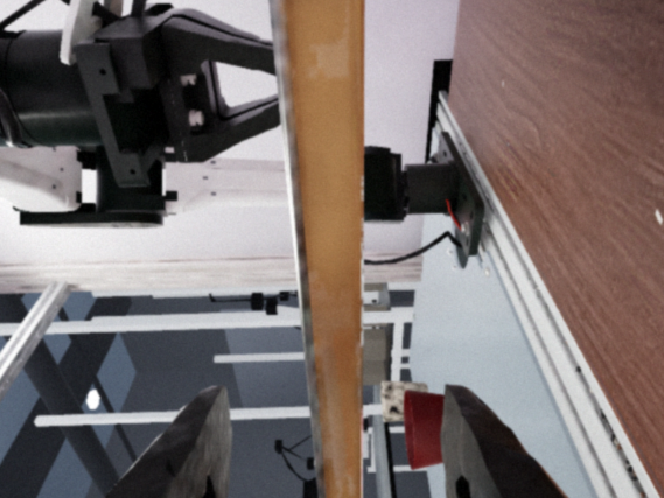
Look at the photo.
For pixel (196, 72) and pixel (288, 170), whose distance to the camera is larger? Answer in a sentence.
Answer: I'd go with pixel (196, 72).
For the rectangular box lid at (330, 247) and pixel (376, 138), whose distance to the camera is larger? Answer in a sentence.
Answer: I'd go with pixel (376, 138).
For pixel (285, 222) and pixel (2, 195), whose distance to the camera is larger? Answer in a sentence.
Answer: I'd go with pixel (285, 222).
